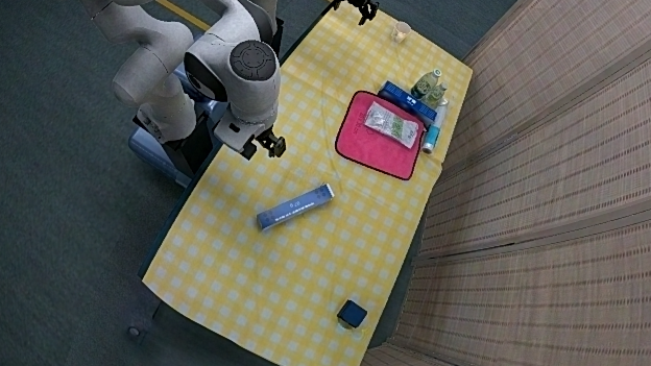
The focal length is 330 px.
[request] How far is the pinkish-red cloth at column 352, row 141 from me, looking through this camera?
[A] 28.6 cm
[B] 232.9 cm
[C] 57.5 cm
[D] 115.7 cm
[reply] [D]
[request] Does the pinkish-red cloth at column 352, row 141 surpass 10 cm in width?
[A] No
[B] Yes
[reply] [B]
[request] i need the depth for the dark blue long box at column 390, row 89
[A] 221.2 cm
[B] 123.9 cm
[reply] [B]
[request] Find the distance between the blue cookie box at column 317, row 196 and the camera.
[A] 59.2 cm
[B] 172.1 cm
[C] 100.9 cm
[D] 293.5 cm
[reply] [C]
